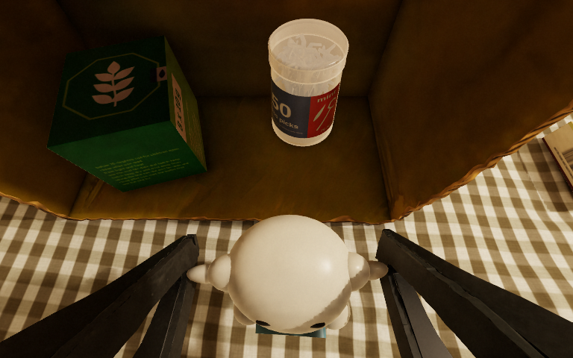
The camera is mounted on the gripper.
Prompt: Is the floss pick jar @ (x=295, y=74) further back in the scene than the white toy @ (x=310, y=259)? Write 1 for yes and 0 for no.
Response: 1

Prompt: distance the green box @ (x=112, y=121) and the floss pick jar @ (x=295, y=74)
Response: approx. 0.13 m

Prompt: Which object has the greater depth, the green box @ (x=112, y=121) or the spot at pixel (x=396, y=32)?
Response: the spot at pixel (x=396, y=32)

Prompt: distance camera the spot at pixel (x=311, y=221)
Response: approx. 0.09 m

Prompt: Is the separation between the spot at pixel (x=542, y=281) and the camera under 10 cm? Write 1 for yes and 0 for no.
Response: 0

